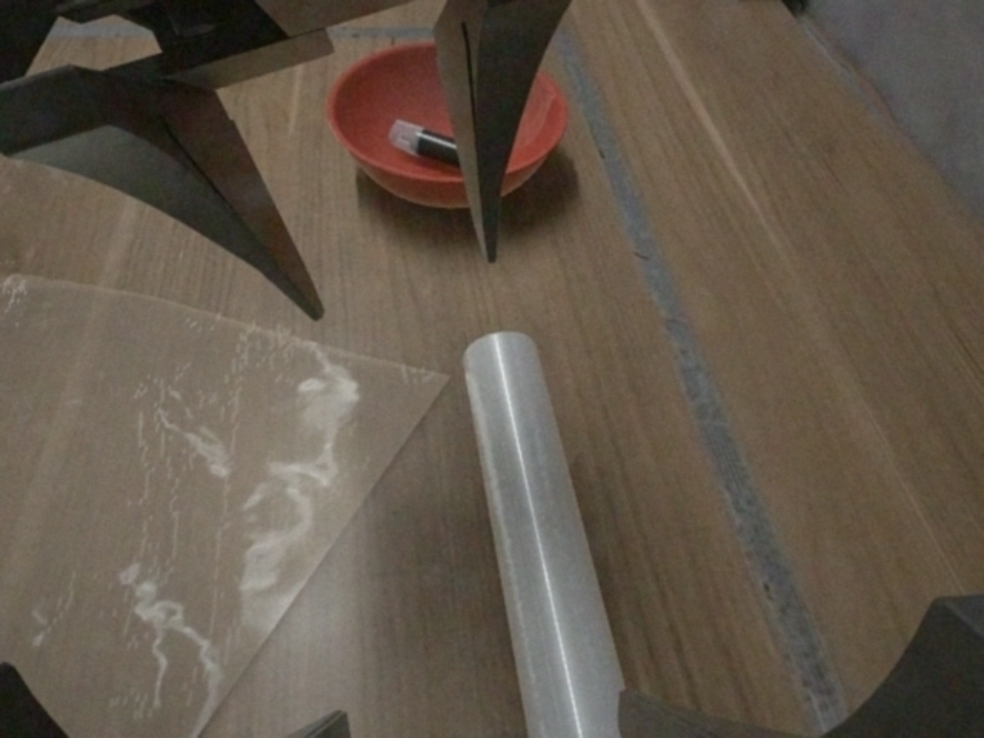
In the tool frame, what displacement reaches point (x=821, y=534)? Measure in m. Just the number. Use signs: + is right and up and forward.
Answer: [+0.18, -0.06, +0.14]
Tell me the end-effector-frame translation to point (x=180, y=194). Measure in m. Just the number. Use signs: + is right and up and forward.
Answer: [-0.07, +0.12, +0.05]
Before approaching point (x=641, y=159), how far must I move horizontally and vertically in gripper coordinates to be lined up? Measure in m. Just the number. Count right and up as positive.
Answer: [+0.14, +0.11]
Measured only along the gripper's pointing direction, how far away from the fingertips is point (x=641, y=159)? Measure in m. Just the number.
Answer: 0.39
